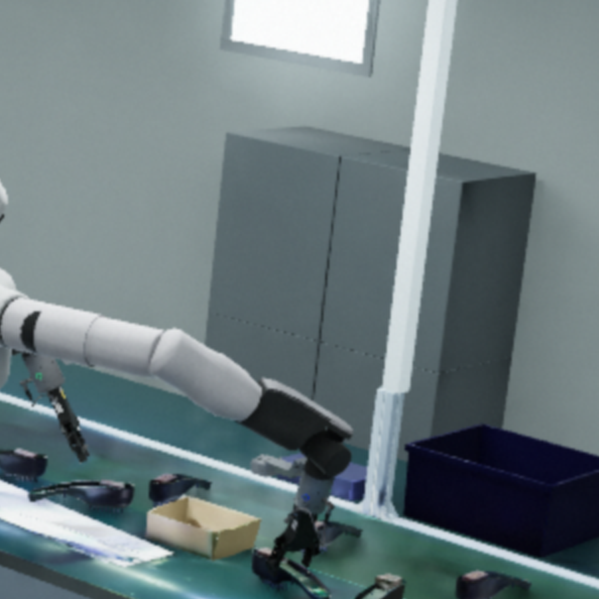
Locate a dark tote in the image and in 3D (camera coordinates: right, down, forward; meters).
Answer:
(488, 484), at (0.372, 0.364, 4.647)

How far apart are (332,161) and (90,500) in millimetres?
1318

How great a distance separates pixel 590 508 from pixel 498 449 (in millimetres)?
302

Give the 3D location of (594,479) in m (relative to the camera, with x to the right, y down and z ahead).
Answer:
(0.583, 0.355, 4.689)

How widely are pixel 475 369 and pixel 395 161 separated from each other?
1.715 ft

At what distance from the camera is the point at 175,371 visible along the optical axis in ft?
12.86

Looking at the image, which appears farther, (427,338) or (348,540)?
(427,338)

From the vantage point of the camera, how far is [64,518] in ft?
14.79

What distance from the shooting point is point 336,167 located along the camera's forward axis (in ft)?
18.25

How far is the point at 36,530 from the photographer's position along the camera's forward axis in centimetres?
441.1

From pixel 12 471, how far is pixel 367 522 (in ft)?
2.35

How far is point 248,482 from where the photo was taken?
193.28 inches

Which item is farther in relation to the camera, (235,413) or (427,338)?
(427,338)

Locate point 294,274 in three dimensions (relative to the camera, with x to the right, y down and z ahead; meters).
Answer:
(-0.012, -0.059, 5.667)

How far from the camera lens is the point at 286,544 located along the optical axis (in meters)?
4.15

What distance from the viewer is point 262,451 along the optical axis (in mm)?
5144

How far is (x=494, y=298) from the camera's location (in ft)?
18.33

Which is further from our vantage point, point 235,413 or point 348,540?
point 348,540
